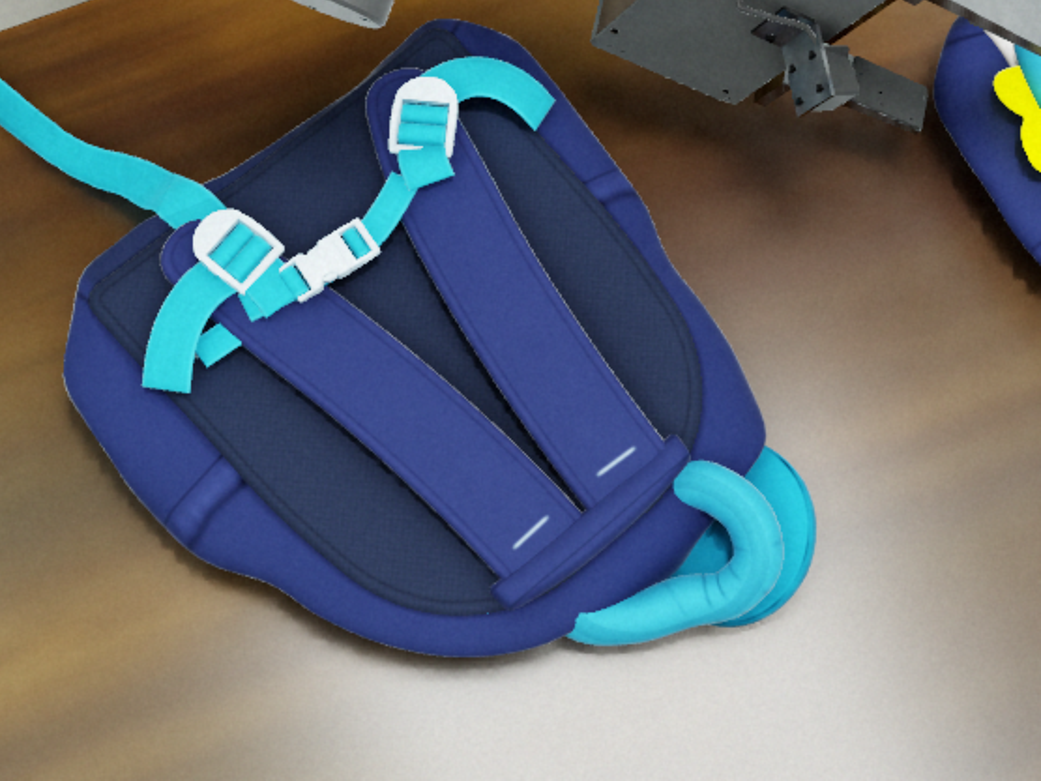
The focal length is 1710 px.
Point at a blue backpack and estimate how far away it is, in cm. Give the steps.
Location: (472, 283)
Endpoints: (123, 480), (625, 175)
Size in pixels = √((625 − 123)² + (480 − 175)²) = 587 px
True size ≈ 28.8 cm
Depth = focal length × true size ÷ size in pixels = 1710 × 28.8 ÷ 587 = 83.9 cm
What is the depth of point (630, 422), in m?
0.794
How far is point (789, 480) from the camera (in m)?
0.809
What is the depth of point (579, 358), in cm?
80.1
